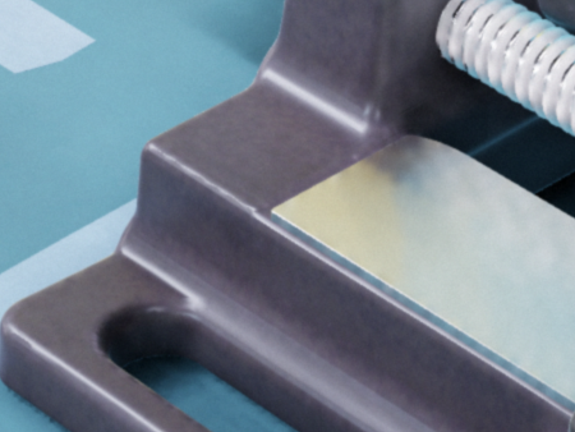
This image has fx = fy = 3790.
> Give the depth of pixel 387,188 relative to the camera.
About 22.9 inches.
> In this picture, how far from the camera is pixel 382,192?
About 22.9 inches.
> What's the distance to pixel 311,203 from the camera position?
About 22.8 inches.
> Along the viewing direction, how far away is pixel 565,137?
About 24.8 inches.
